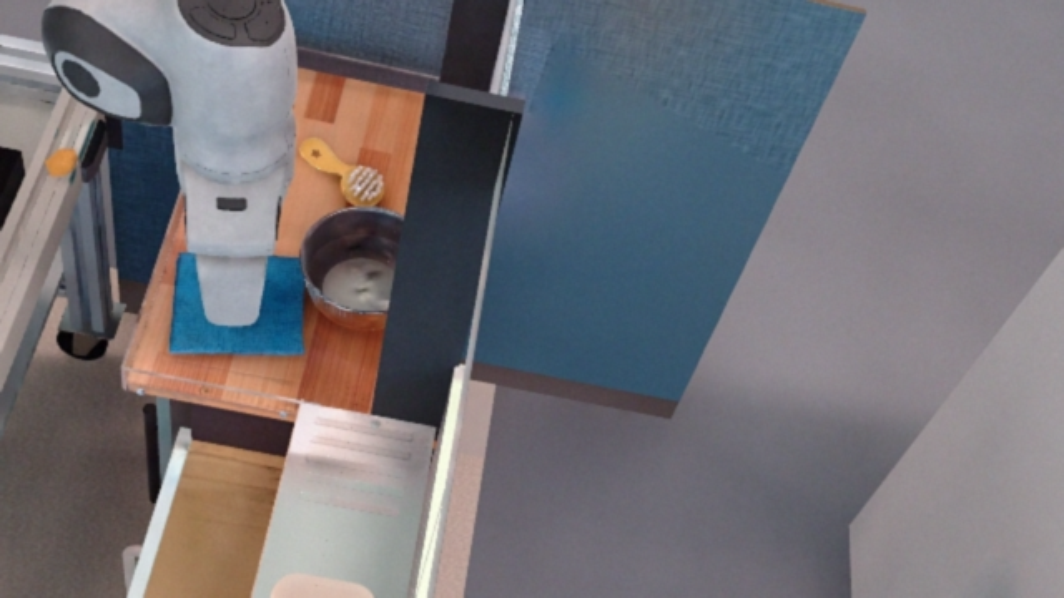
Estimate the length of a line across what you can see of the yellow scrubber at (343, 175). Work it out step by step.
Physical size ≈ 9.1 cm
Endpoints: (299, 152), (382, 196)
Apparent size = sqrt((382 - 299)^2 + (196 - 152)^2) = 94 px
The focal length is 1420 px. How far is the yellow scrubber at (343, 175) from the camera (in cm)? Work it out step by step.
Depth = focal length * physical size / apparent size = 1420 * 9.1 / 94 = 137.5 cm
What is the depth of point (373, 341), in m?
1.210
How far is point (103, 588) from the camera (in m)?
1.572
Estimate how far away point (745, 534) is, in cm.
176.4
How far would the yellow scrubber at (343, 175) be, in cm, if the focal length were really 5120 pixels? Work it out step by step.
Depth = focal length * physical size / apparent size = 5120 * 9.1 / 94 = 495.7 cm
